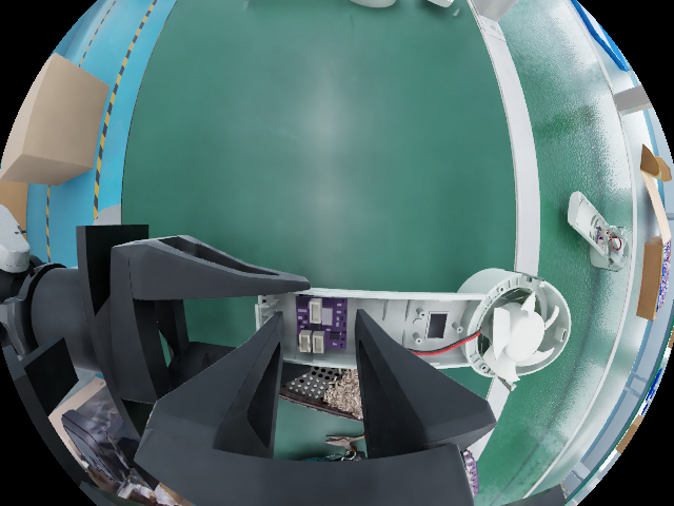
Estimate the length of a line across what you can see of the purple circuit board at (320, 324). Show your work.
True size ≈ 2.5 cm
Edges: (296, 324), (346, 324)
Size in the image = 346 - 296 = 50 px
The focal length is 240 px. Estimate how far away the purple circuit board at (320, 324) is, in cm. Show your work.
Depth = focal length * true size / size in the image = 240 * 2.5 / 50 = 12.0 cm
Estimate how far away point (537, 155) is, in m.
0.19
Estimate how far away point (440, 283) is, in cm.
19.6
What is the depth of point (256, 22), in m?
0.16
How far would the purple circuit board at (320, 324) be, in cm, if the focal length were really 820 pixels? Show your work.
Depth = focal length * true size / size in the image = 820 * 2.5 / 50 = 41.0 cm
